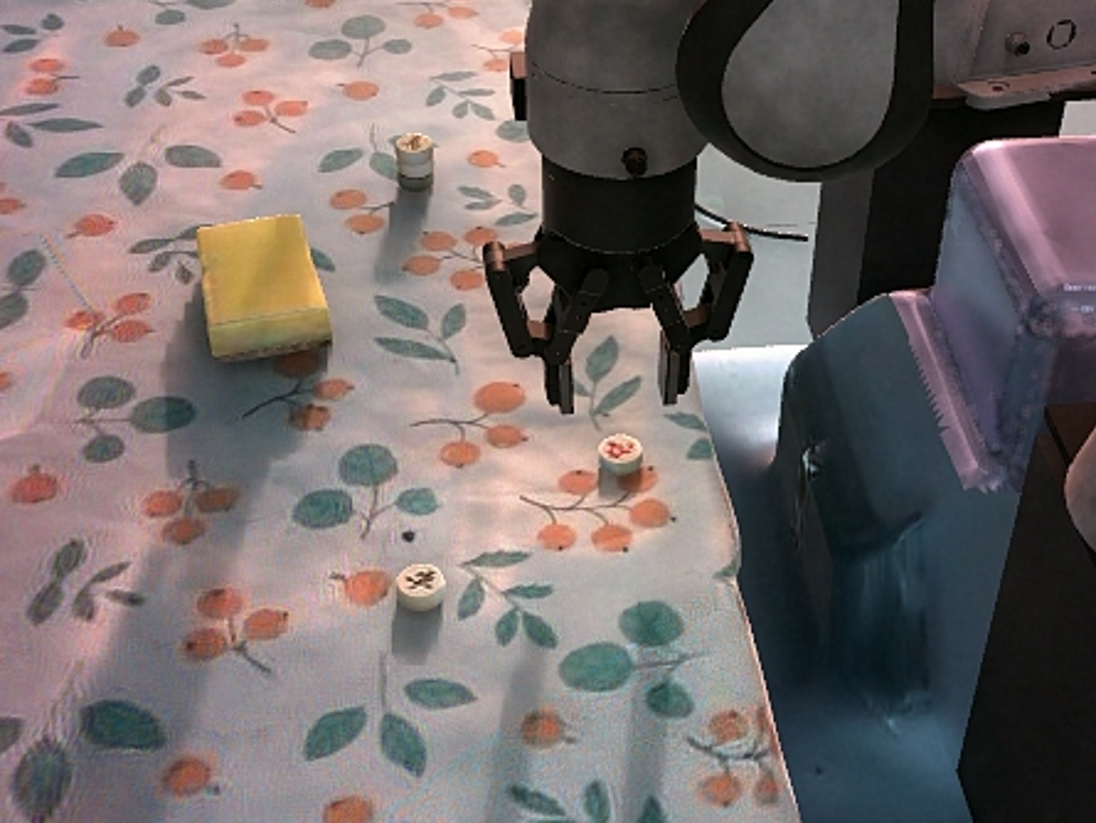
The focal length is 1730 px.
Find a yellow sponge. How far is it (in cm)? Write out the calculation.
Location: (274, 306)
Opposite edges: (204, 297), (317, 278)
Apparent size = √((317 - 204)² + (297 - 278)²) = 115 px
True size ≈ 6.6 cm
Depth = focal length × true size / apparent size = 1730 × 6.6 / 115 = 99.3 cm
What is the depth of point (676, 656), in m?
0.85
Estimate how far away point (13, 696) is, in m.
0.82
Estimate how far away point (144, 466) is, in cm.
94.4
